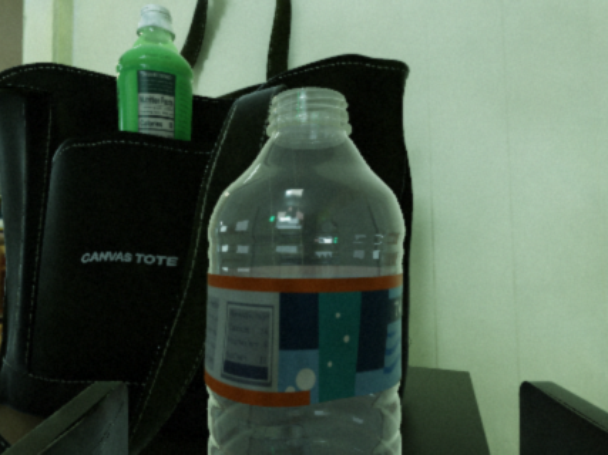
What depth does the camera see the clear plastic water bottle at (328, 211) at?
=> 0.11 m
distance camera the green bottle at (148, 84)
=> 0.32 m
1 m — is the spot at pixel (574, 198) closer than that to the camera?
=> yes
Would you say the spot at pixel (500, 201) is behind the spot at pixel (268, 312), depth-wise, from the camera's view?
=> yes
